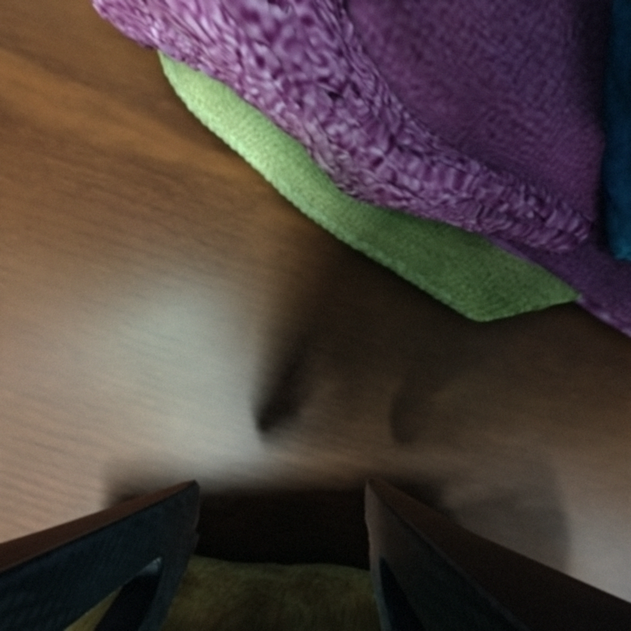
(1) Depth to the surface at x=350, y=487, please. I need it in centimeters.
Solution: 8.3 cm
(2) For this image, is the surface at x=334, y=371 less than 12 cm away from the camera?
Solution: Yes
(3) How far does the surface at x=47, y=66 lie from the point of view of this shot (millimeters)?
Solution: 67 mm
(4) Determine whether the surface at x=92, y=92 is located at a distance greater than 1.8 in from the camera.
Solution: Yes
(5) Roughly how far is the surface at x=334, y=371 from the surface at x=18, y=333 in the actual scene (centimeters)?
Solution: 10.9 cm
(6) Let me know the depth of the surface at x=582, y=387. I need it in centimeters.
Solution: 7.8 cm
